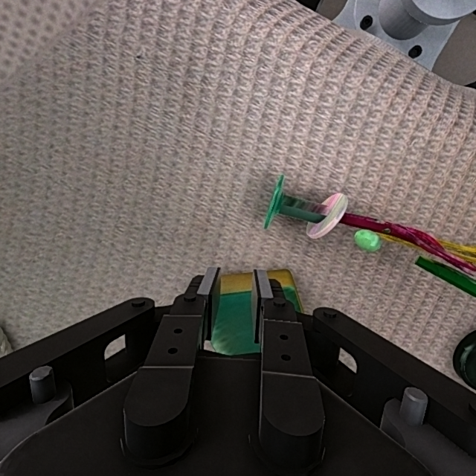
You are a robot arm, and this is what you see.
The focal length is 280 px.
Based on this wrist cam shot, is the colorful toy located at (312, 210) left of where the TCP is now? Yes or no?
No
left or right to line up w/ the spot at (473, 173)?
To center on the spot at (473, 173), the arm must translate right.
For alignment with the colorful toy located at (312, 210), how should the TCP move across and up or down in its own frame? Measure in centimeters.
In the tool frame, pointing the fingers straight at the colorful toy located at (312, 210) calls for a shift of 4.8 centimeters to the right and 3.5 centimeters up.
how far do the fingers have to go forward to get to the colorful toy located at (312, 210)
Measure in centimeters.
Projected onto the approach axis, the distance from the fingertips to the colorful toy located at (312, 210) comes to 4.6 centimeters.
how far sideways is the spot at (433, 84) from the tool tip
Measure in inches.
To line the gripper up with the spot at (433, 84), it needs to move 5.4 inches to the right.
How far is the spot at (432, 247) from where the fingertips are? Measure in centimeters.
The straight-line distance between the gripper tips and the spot at (432, 247) is 11.4 centimeters.
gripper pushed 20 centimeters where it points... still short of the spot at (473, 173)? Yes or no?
No
